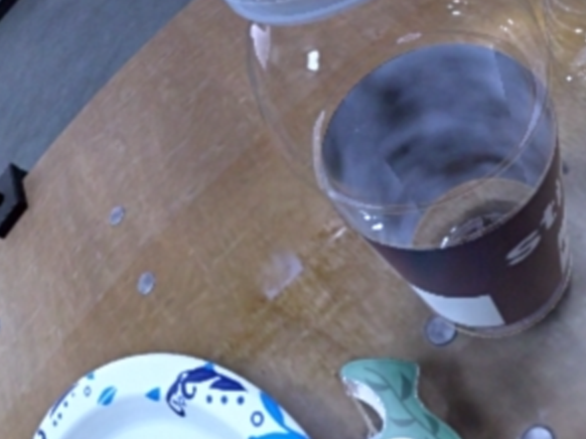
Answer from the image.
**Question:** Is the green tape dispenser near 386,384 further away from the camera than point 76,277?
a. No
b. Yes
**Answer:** a.

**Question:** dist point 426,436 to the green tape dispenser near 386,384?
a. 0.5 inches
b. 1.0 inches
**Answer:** b.

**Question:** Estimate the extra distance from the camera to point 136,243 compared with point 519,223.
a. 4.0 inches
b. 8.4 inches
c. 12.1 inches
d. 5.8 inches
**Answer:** b.

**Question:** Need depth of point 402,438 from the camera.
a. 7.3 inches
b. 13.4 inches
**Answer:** a.

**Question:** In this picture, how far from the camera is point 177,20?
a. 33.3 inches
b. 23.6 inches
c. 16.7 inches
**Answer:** c.

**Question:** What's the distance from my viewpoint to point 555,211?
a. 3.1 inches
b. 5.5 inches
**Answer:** b.

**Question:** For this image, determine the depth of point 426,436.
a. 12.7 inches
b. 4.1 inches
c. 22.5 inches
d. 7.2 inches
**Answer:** d.

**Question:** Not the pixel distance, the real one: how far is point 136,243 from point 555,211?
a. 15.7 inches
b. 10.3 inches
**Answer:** b.

